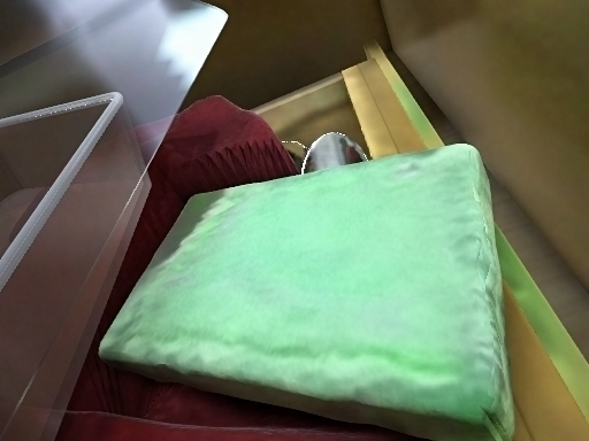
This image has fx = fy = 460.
please estimate depth for the green cloth at pixel (369, 299)
No need to be exact.
The camera is 9 centimetres from the green cloth at pixel (369, 299).
What's the distance to point (310, 30) from the camera position? No need to be exact.
Point (310, 30) sits about 39 centimetres away.
Estimate the distance from the camera to point (492, 180). No need to be exact.
I'd estimate 22 centimetres.
How far back from point (259, 339) is point (276, 92) along the optical axis? No need to be exact.
About 32 centimetres further away.
Who's farther from the camera here, point (252, 395) or point (461, 87)?
Point (461, 87) is the more distant one.
How far is point (288, 296) from where the picture was taken? No need to be exact.
10 centimetres.
So how far is point (252, 395) from the green cloth at pixel (369, 299)? No need to be exact.
The distance is about 3 centimetres.
